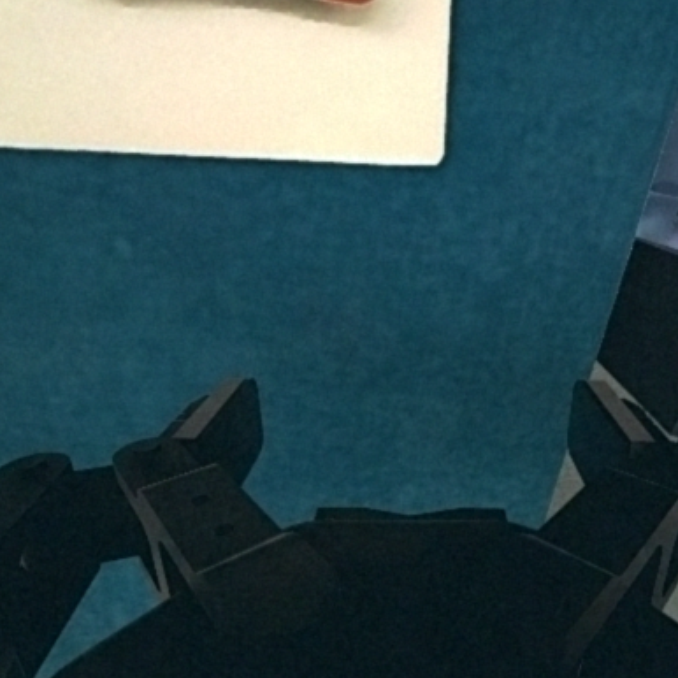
The distance from the camera to the point at <475, 116> is 366 mm.
The distance from the camera to the point at <122, 369> is 450 mm.
The point at <552, 194> is at a depth of 375 mm.
The distance between the lens and the point at <392, 274> is 404 mm.
Of the pair the point at <290, 366> and the point at <464, 619>, the one farther out is the point at <290, 366>.
Seen from the camera, the point at <376, 269> lies at a depth of 404 mm.
Going straight from the point at <464, 619> to the point at <376, 269> covers 355 mm.
